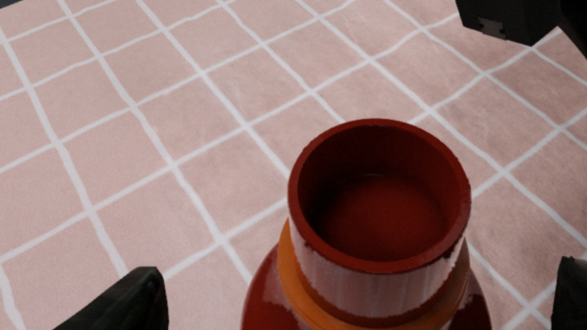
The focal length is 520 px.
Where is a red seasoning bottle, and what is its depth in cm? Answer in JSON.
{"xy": [372, 300], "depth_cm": 6.6}
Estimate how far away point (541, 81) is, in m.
0.28
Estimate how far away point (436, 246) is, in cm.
6.3
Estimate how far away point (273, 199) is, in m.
0.23
